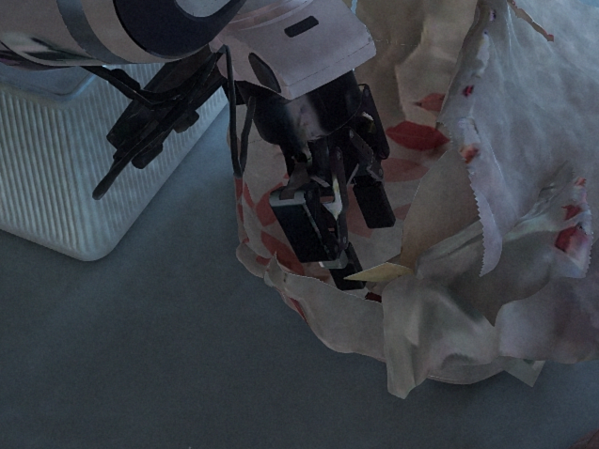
Distance between the point at [88, 255] and the point at [497, 135] please
I need it in centimeters. Round it. Return JSON.
Answer: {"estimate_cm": 36}
Distance between the point at [273, 311] and the point at [251, 196] please
I need it in centimeters. Round it. Return JSON.
Answer: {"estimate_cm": 11}
Distance between the point at [434, 362] and the point at [29, 446] please
I need it in centimeters. Round it. Return JSON.
Answer: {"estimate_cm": 30}
How far away from the viewer does the point at [497, 135] sit? I need it in centimeters. Round it. Return JSON.
Answer: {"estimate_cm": 85}
Estimate depth: the point at [434, 362]. I need it in centimeters. Round it. Return JSON.
Answer: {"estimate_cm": 84}
